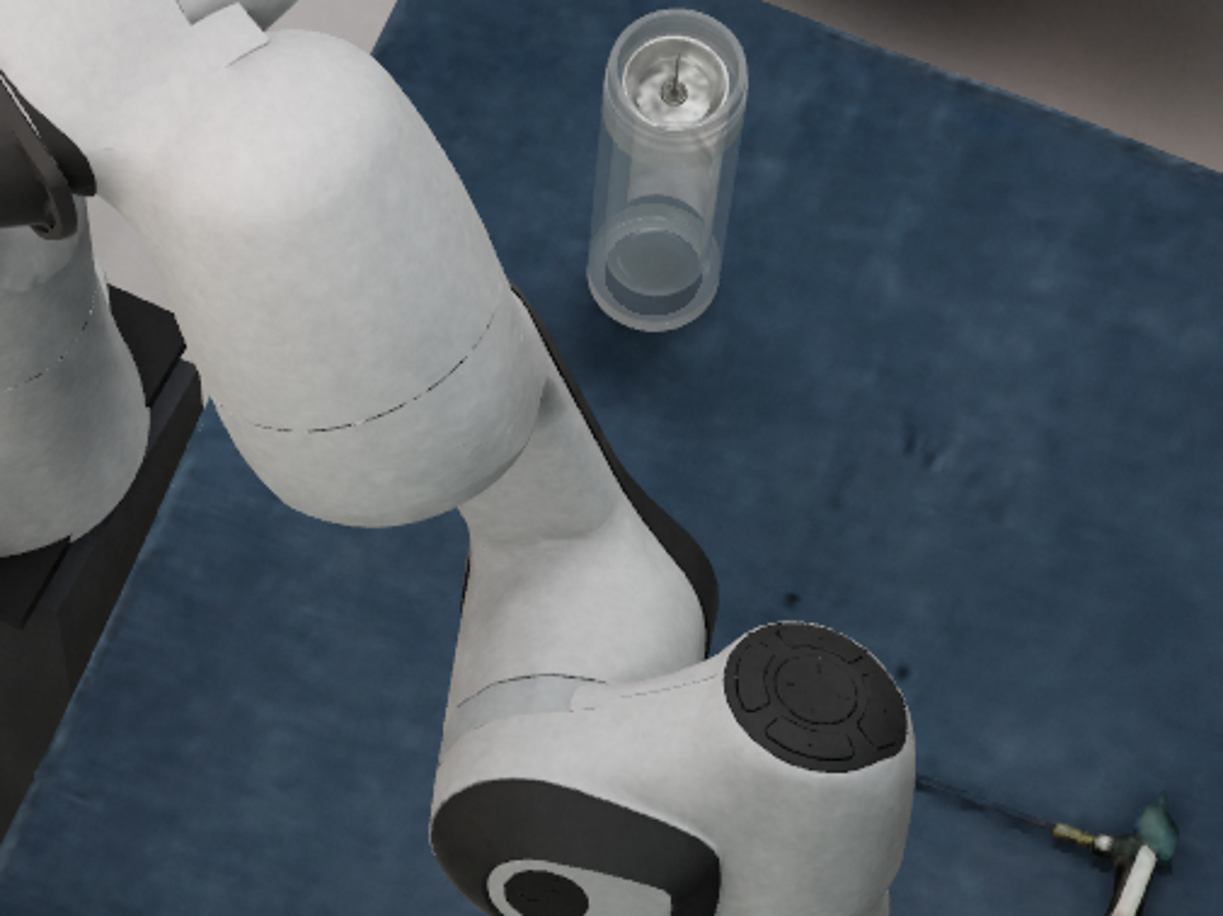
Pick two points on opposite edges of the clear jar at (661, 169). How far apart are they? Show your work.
Physical size ≈ 6.2 cm
Opposite edges: (595, 162), (733, 177)
Size in pixels = √((733 − 595)² + (177 − 162)²) = 139 px
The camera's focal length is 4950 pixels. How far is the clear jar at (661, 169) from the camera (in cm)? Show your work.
Distance from the camera = focal length × physical size / size in pixels = 4950 × 6.2 / 139 = 220.8 cm
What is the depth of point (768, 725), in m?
1.812
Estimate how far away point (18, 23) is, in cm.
161.7
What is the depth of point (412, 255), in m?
1.640
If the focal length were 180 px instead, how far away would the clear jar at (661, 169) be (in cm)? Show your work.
Distance from the camera = focal length × physical size / size in pixels = 180 × 6.2 / 139 = 8.0 cm
